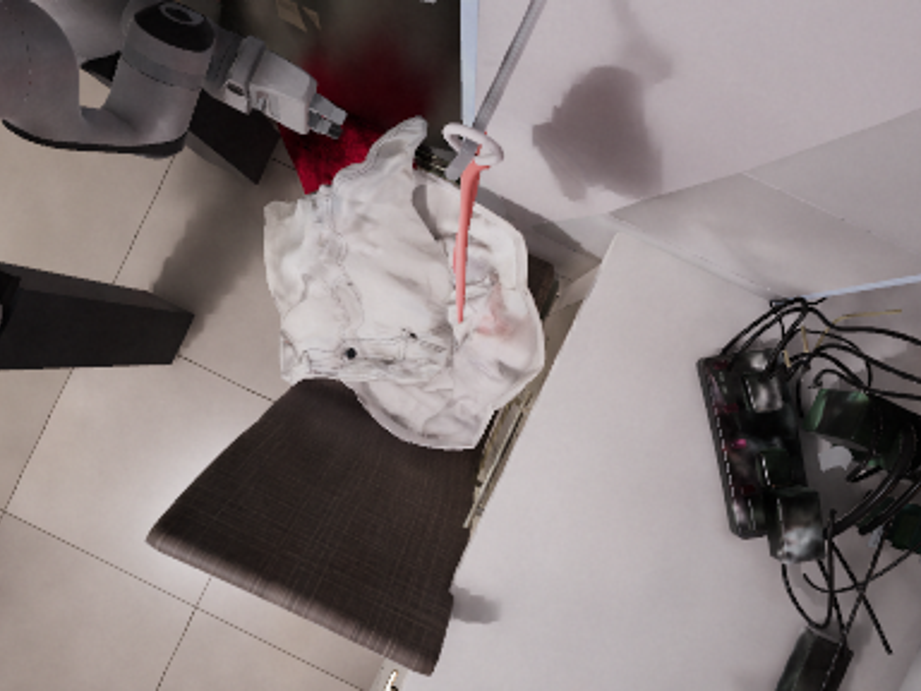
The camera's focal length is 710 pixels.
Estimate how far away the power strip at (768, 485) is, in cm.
86.7
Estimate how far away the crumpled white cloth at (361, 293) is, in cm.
101.1
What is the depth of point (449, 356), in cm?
106.9
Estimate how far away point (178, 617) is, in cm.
178.2
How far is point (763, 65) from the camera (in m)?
0.428
